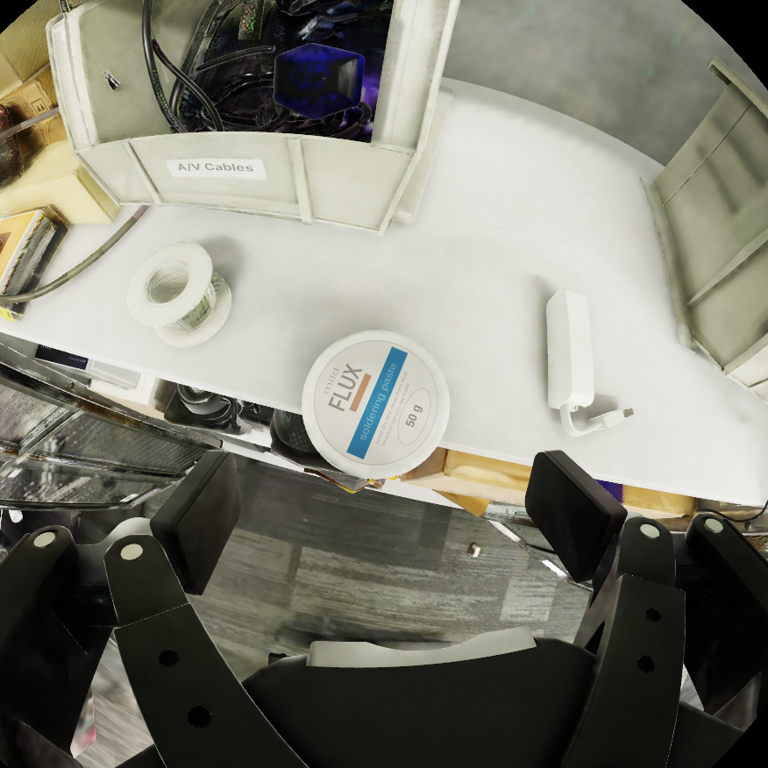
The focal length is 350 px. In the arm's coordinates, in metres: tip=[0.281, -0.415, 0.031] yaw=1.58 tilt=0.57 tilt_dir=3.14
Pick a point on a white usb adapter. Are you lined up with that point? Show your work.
White usb adapter: pixel (576, 379)
Spot straight below the gripper: (381, 463)
Gap right in the image ≈ 0.102 m
Gap up in the image ≈ 0.039 m
Image right, in the arm's axes = (cos(yaw), sin(yaw)) = (cos(1.58), sin(1.58)) = (-0.009, 1.000)
Image up, in the arm's axes = (-sin(yaw), cos(yaw)) = (-1.000, -0.009)
Move = gap right · image right + gap up · image up = 0.102 · (-0.009, 1.000) + 0.039 · (-1.000, -0.009) = (-0.040, 0.102) m
Target = tip + move = (0.281, -0.415) + (-0.040, 0.102) = (0.241, -0.313) m
Distance to move = √((-0.040)² + 0.102²) = 0.110 m
Lined up (within 0.02 m)? 0.110 ≥ 0.02, so no
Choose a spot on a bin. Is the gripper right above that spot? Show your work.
Bin: pixel (732, 291)
Spot straight below the gripper: (381, 463)
Gap right in the image ≈ 0.264 m
Gap up in the image ≈ 0.101 m
Image right, in the arm's axes = (cos(yaw), sin(yaw)) = (cos(1.58), sin(1.58)) = (-0.009, 1.000)
Image up, in the arm's axes = (-sin(yaw), cos(yaw)) = (-1.000, -0.009)
Move = gap right · image right + gap up · image up = 0.264 · (-0.009, 1.000) + 0.101 · (-1.000, -0.009) = (-0.103, 0.263) m
Target = tip + move = (0.281, -0.415) + (-0.103, 0.263) = (0.178, -0.152) m
Distance to move = √((-0.103)² + 0.263²) = 0.282 m
Lined up (within 0.02 m)? 0.282 ≥ 0.02, so no
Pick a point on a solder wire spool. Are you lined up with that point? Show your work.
Solder wire spool: pixel (171, 271)
Spot straight below the gripper: (381, 463)
Gap right in the image ≈ -0.116 m
Gap up in the image ≈ 0.104 m
Image right, in the arm's axes = (cos(yaw), sin(yaw)) = (cos(1.58), sin(1.58)) = (-0.009, 1.000)
Image up, in the arm's axes = (-sin(yaw), cos(yaw)) = (-1.000, -0.009)
Move = gap right · image right + gap up · image up = -0.116 · (-0.009, 1.000) + 0.104 · (-1.000, -0.009) = (-0.103, -0.117) m
Target = tip + move = (0.281, -0.415) + (-0.103, -0.117) = (0.178, -0.532) m
Distance to move = √((-0.103)² + (-0.117)²) = 0.156 m
Lined up (within 0.02 m)? 0.156 ≥ 0.02, so no
